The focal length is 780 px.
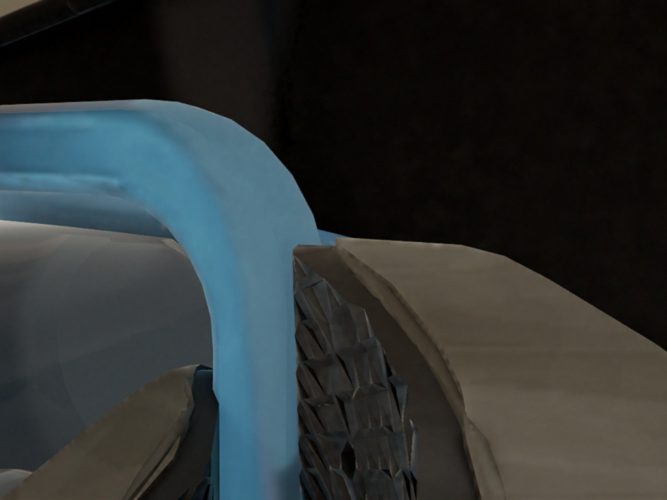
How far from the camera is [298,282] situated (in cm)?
4.6

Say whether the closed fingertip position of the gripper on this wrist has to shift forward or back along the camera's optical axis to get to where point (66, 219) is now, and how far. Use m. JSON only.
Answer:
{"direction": "forward", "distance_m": 0.029}

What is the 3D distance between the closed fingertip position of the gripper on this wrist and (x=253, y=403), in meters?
0.019

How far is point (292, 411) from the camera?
0.197 feet

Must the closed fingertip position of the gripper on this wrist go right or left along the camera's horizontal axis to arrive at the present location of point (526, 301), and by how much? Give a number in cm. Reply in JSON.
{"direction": "right", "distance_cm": 1.6}

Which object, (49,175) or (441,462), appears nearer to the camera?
(441,462)

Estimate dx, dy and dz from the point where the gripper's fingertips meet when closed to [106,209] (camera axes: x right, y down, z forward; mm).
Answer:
(-19, -19, 7)

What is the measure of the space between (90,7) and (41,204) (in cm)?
7.7

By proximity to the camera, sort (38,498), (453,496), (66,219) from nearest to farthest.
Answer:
1. (453,496)
2. (38,498)
3. (66,219)

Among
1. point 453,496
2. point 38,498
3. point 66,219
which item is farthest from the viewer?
point 66,219

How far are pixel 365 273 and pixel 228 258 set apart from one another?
20mm

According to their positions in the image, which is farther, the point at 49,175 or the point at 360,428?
the point at 49,175

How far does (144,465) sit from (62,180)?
28 mm

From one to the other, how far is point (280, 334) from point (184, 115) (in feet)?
0.065

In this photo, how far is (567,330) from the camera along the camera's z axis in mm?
38

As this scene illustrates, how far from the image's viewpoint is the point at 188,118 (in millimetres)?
64

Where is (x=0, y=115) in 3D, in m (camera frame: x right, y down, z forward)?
(-0.031, -0.013, 0.072)

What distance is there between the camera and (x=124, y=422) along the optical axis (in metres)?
0.059

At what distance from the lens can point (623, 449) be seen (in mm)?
33

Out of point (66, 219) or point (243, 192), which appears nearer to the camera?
point (243, 192)

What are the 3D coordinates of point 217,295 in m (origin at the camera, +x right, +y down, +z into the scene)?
(-0.009, 0.004, 0.061)

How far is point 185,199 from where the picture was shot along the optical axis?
0.062m

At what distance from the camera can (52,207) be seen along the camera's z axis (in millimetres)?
89

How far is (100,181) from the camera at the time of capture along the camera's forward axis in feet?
0.219

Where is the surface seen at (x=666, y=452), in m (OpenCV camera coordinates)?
(0.014, 0.008, 0.033)
